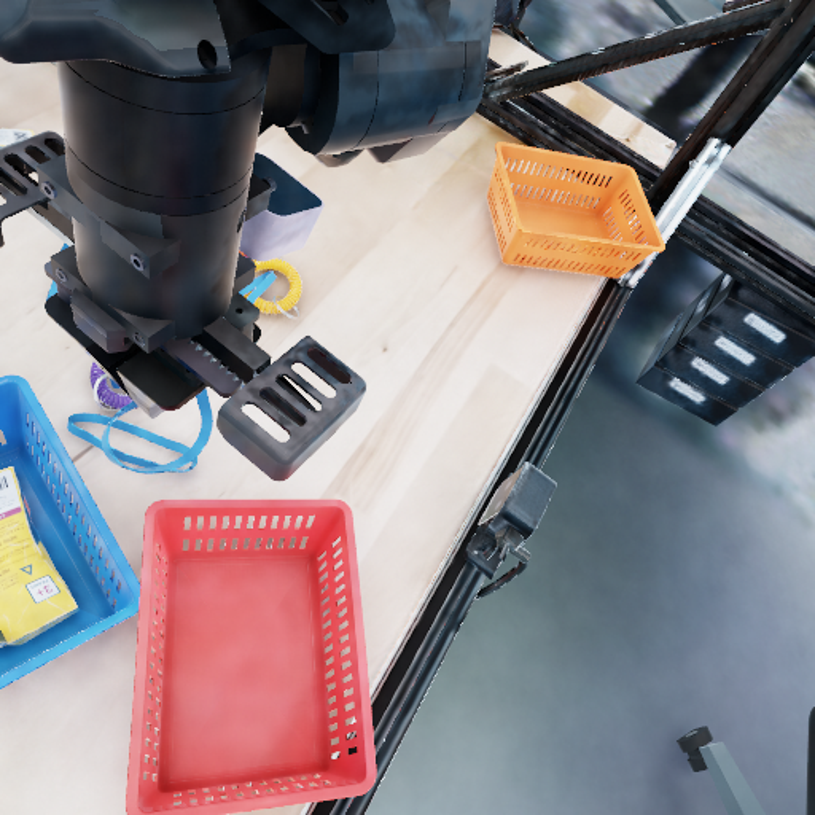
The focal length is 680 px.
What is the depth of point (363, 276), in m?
0.570
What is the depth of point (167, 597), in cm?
39.3
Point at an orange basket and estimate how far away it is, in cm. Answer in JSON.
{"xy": [553, 236], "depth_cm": 58.2}
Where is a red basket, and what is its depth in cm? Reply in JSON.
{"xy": [212, 701], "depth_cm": 37.5}
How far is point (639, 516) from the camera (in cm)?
156.7
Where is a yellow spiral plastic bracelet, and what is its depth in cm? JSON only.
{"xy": [274, 263], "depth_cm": 53.7}
